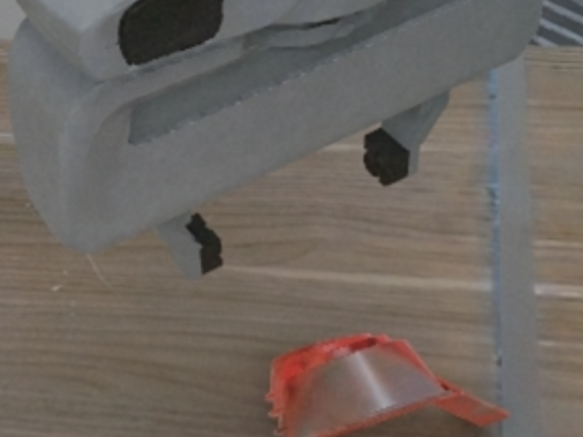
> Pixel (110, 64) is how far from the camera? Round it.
Roughly 0.27 m.
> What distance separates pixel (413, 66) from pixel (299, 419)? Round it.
Roughly 0.16 m.
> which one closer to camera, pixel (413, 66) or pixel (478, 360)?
Pixel (413, 66).
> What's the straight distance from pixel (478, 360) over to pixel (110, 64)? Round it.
Roughly 0.31 m.
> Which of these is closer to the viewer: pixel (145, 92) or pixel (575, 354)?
Pixel (145, 92).
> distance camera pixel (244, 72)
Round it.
Roughly 0.32 m.
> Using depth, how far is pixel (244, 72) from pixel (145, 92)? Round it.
Roughly 0.04 m.
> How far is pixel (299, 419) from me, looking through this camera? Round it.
Roughly 0.43 m.
